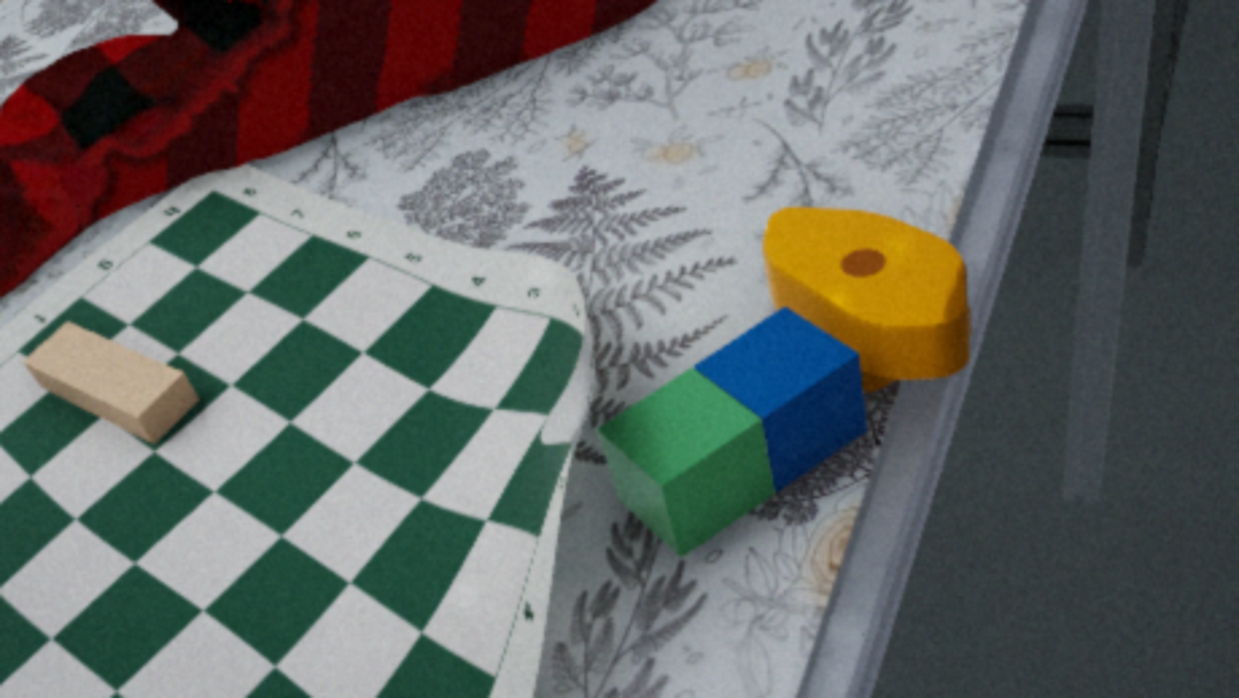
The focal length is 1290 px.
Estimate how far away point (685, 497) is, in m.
0.36
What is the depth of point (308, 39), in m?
0.56
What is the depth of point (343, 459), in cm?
44.1
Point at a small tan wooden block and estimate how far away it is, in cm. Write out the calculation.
Pixel: (168, 394)
Edge pixels: (94, 414), (127, 348)
Size in pixels = sqrt((127 - 94)^2 + (414 - 348)^2) = 74 px
Real size: about 2.8 cm
Distance = focal length * real size / size in pixels = 1290 * 2.8 / 74 = 48.8 cm
